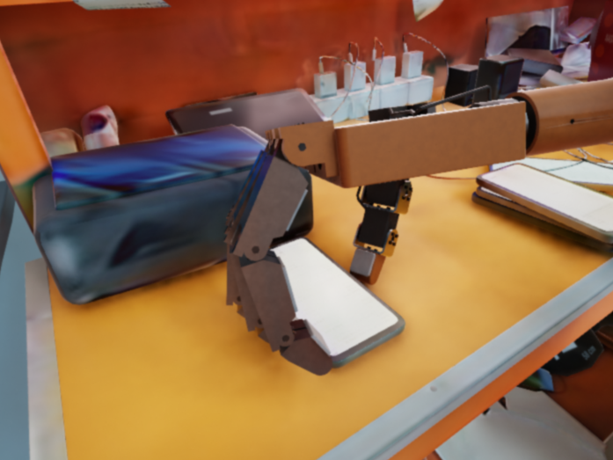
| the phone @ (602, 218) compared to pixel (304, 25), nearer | The phone @ (602, 218) |
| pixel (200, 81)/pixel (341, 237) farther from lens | Pixel (200, 81) |
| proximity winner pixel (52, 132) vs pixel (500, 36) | Pixel (52, 132) |
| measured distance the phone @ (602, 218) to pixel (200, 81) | 0.636 m |
